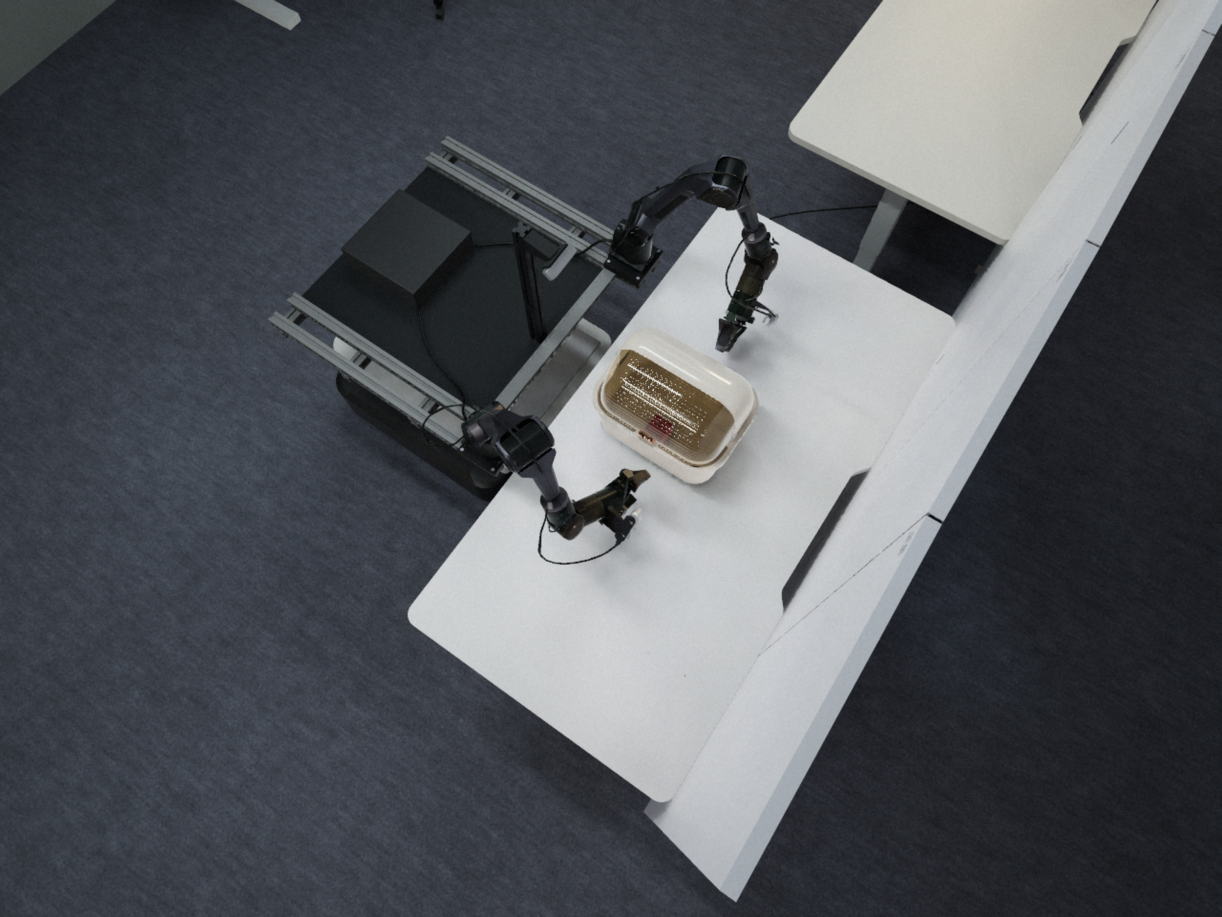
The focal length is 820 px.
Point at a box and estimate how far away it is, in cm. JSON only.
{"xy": [694, 402], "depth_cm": 175.0}
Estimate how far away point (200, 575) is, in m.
2.629
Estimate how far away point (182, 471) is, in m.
2.760
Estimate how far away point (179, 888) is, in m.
2.301
